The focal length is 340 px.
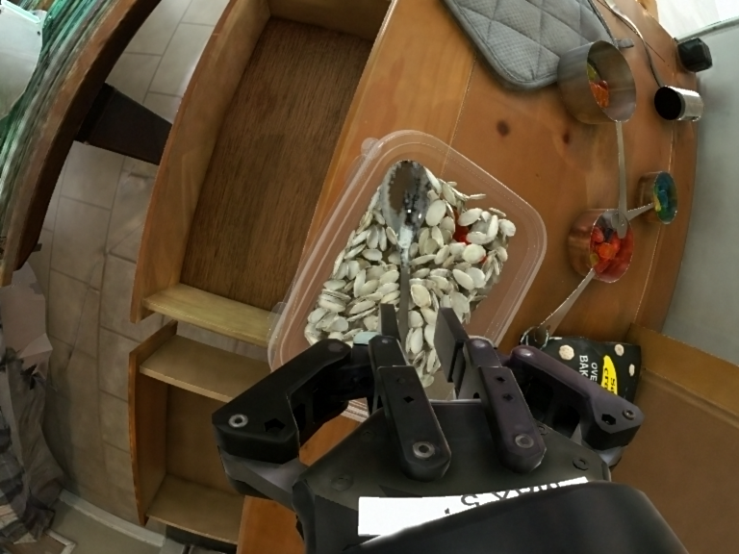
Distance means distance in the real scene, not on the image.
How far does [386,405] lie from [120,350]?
142.3 centimetres

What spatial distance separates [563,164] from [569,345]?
0.582 ft

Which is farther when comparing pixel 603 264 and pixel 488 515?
pixel 603 264

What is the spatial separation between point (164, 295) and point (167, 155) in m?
0.193

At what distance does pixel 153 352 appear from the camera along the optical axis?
0.411 meters

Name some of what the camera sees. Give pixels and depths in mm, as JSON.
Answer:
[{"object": "spoon", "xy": [399, 215], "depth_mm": 222}, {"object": "largest metal measuring cup", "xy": [576, 62], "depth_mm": 219}, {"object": "metal utensil", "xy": [622, 13], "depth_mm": 248}]

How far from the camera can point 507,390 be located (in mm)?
88

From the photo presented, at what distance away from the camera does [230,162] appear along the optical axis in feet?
1.518

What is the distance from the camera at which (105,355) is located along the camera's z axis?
105.3 cm

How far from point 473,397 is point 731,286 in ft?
1.570

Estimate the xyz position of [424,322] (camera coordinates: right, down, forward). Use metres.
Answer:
(0.040, 0.033, 0.240)

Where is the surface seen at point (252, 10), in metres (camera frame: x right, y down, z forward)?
(-0.169, -0.386, 0.355)

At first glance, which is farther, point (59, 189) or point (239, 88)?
point (59, 189)

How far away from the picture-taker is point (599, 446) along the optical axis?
0.246ft

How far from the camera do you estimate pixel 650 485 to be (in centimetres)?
22.1

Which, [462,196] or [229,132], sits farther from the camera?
[229,132]

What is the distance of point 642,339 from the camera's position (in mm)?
300

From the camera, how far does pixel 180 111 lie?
12.63 inches
